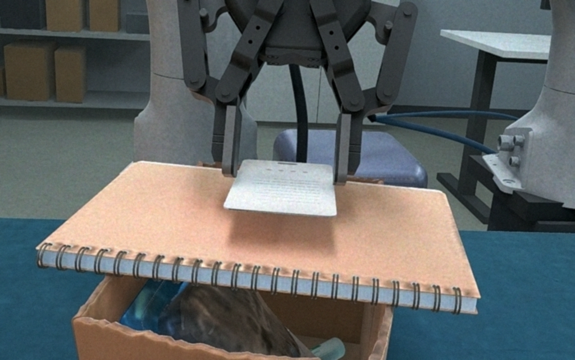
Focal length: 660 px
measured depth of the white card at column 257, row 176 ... 386 mm
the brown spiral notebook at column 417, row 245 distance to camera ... 357 mm
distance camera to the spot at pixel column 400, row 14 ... 369 mm
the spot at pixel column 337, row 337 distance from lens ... 534 mm
